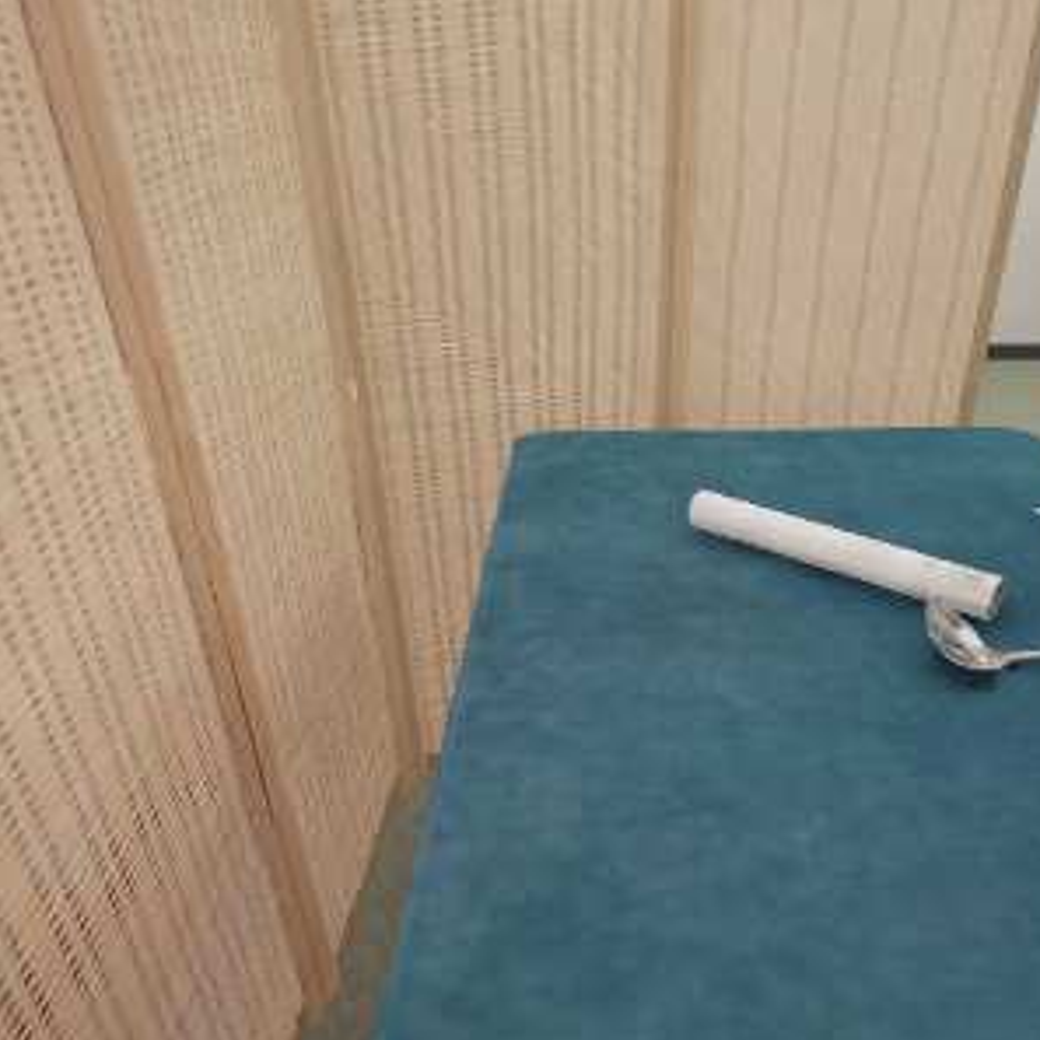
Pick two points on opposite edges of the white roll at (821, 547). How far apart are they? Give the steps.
True size ≈ 30.3 cm
Edge pixels: (690, 509), (1001, 600)
Apparent size = √((1001 − 690)² + (600 − 509)²) = 324 px
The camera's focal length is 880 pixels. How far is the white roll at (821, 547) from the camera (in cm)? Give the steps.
Depth = focal length × true size / apparent size = 880 × 30.3 / 324 = 82.3 cm
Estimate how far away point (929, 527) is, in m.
0.914
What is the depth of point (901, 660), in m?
0.686
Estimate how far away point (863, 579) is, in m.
0.795
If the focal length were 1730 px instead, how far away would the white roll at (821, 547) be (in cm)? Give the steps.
Depth = focal length × true size / apparent size = 1730 × 30.3 / 324 = 161.8 cm
